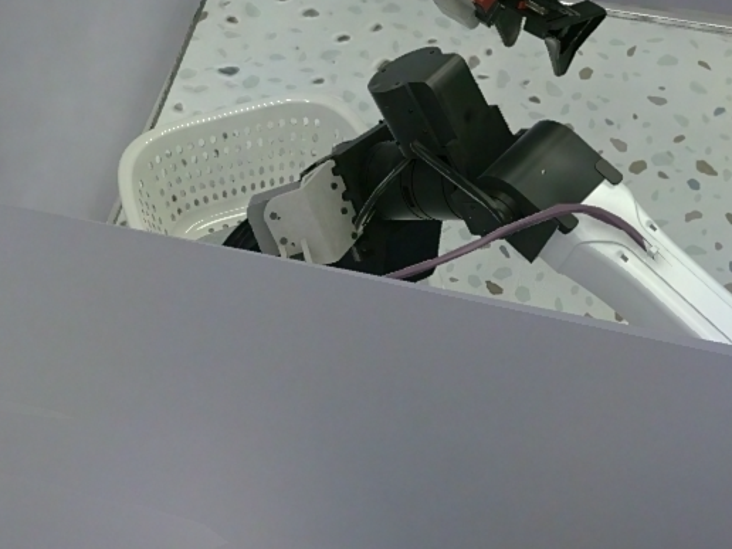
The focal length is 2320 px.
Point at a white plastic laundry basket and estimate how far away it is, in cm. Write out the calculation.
Location: (224, 119)
Endpoints: (121, 202), (360, 117)
Apparent size = √((360 - 121)² + (202 - 117)²) = 254 px
Actual size ≈ 23.9 cm
Distance = focal length · actual size / apparent size = 2320 · 23.9 / 254 = 218.3 cm
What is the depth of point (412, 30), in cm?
239.8
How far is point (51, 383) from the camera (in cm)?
110.6
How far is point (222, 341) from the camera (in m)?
1.049
